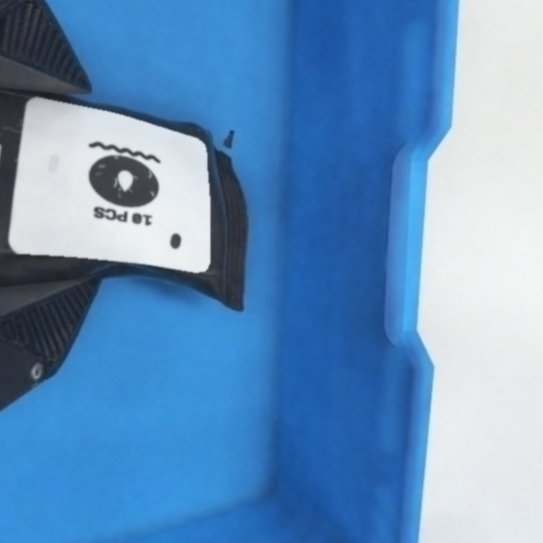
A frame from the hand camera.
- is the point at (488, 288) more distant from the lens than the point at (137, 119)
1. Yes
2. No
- 1
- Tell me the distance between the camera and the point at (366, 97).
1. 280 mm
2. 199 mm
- 2
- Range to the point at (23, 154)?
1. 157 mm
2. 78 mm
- 1
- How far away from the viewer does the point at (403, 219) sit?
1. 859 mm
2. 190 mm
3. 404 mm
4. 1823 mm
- 2
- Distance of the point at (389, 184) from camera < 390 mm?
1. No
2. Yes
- 2
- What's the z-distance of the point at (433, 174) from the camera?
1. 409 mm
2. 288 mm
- 2
